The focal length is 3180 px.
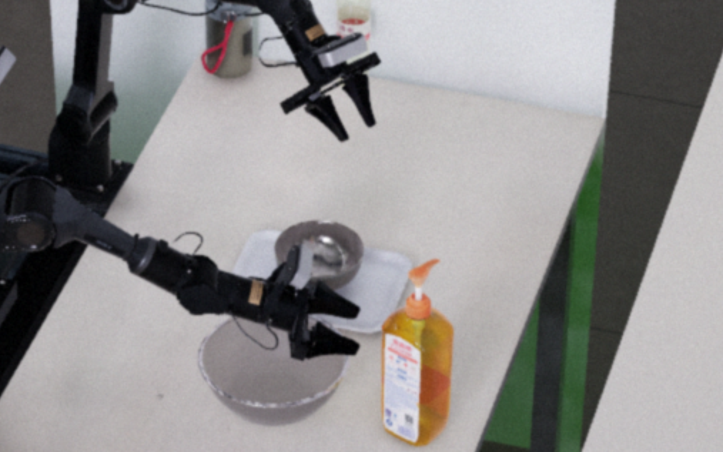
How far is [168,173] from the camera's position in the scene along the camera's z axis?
5.063 meters

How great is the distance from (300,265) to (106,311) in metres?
0.537

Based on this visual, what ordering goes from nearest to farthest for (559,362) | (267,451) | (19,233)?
(19,233) < (267,451) < (559,362)

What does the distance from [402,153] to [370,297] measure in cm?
37.0

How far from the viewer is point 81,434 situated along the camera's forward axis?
4578mm

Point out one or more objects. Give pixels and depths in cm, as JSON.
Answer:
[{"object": "orange soap bottle", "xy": [419, 327], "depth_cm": 445.5}]

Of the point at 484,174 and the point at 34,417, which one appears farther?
the point at 484,174

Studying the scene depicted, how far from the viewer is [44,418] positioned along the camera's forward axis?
15.103 feet

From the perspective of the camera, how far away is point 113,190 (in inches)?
196.05

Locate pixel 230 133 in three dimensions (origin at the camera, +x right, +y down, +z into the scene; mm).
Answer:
(-212, -150, 5148)

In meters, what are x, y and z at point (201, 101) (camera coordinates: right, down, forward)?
(-0.262, -0.203, 5.214)

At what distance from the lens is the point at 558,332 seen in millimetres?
5401

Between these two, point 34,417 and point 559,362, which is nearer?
point 34,417

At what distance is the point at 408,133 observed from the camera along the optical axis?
16.914 feet

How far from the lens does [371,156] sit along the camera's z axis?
5106 mm

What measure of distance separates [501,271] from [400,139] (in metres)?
0.368

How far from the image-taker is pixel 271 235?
4.929 m

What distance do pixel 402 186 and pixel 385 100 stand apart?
0.230 m
